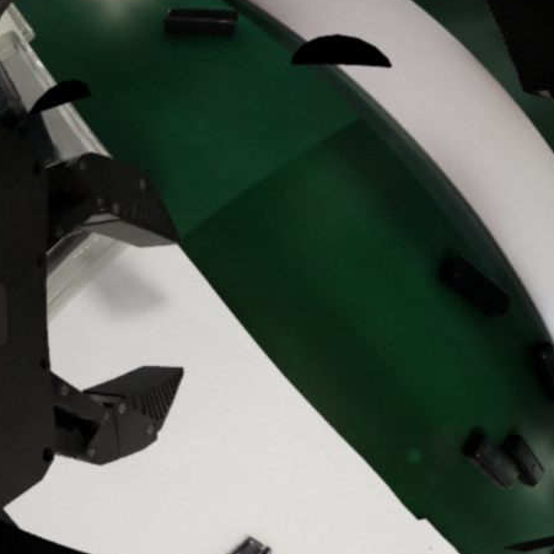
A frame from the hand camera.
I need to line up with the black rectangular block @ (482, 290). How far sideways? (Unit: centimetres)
right 28.1

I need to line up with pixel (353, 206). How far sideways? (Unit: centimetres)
right 13.4

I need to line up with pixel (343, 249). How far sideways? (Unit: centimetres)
right 12.1

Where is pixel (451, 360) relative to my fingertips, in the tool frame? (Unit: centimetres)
right 25.0 / down 6.6 / forward 17.4

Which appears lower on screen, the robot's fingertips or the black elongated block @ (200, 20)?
The robot's fingertips.

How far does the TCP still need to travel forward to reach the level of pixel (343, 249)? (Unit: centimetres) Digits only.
15.3

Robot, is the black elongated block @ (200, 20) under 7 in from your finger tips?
Nope.

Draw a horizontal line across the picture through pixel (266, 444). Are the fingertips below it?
Nope.

